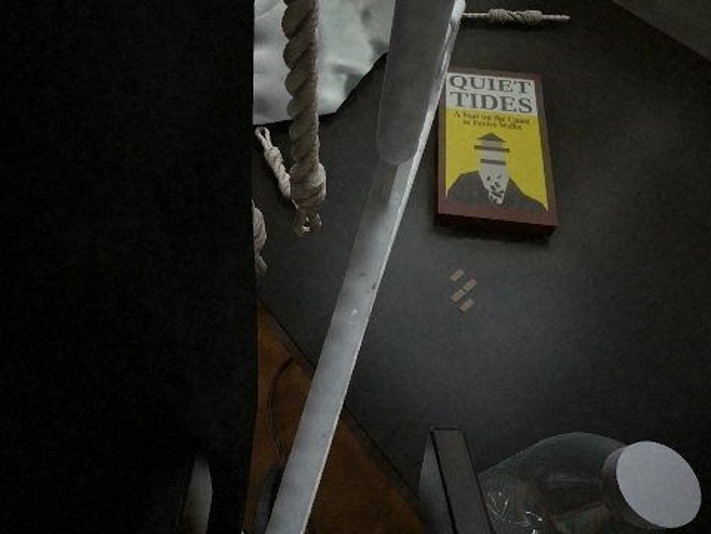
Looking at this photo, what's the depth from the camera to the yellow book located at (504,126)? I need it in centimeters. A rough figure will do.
Approximately 54 cm
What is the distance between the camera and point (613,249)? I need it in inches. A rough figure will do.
Approximately 20 in
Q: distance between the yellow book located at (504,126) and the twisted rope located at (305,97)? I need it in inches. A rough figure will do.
Approximately 16 in
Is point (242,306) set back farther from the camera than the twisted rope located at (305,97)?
No
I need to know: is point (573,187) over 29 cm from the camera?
Yes
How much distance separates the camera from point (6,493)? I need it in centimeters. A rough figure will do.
Approximately 8 cm
